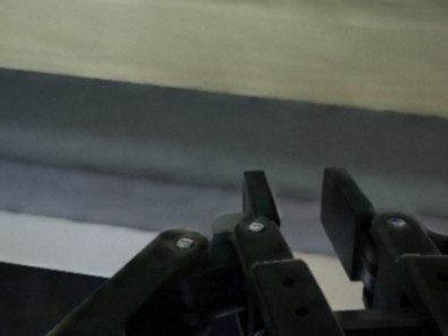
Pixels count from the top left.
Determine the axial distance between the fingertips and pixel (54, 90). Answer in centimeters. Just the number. 15.9
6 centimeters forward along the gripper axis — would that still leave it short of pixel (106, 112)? yep
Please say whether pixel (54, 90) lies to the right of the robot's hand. nope
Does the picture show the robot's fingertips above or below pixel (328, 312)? above
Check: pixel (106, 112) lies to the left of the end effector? yep
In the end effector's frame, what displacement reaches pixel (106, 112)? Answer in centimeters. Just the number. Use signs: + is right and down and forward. -8.9, 1.4, 15.0
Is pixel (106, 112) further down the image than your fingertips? nope
